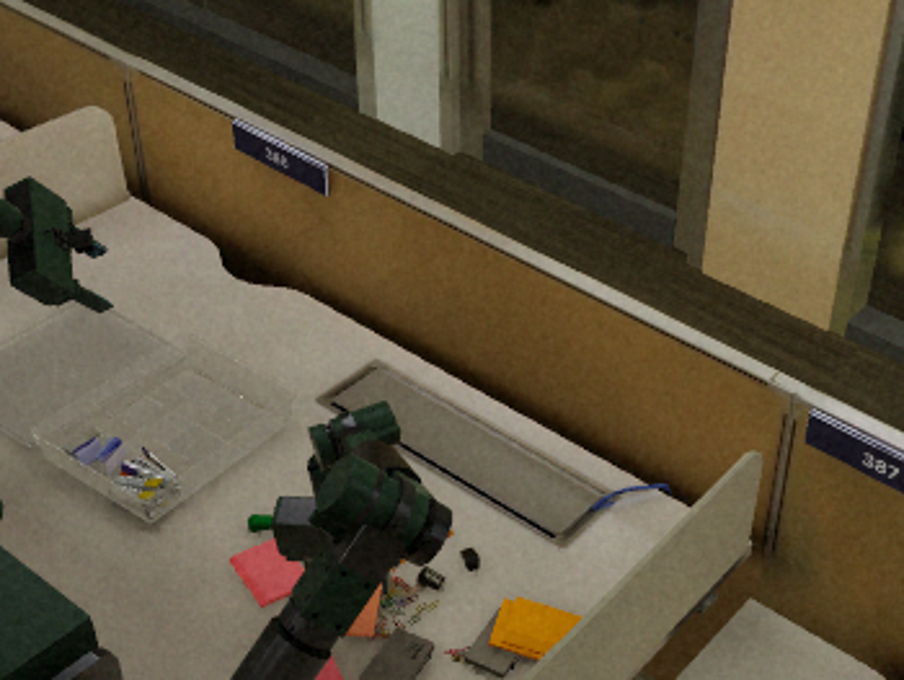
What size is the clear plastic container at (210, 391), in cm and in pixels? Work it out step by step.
Physical size ≈ 30.4 cm
Edge pixels: (83, 480), (245, 362)
Apparent size = √((245 - 83)² + (480 - 362)²) = 200 px
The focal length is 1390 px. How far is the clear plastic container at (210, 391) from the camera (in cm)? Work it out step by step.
Depth = focal length × physical size / apparent size = 1390 × 30.4 / 200 = 211.3 cm
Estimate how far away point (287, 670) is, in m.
1.27
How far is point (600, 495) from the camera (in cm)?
205.4
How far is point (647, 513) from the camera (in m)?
2.03
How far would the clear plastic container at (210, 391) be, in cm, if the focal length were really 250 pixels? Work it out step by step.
Depth = focal length × physical size / apparent size = 250 × 30.4 / 200 = 38.0 cm
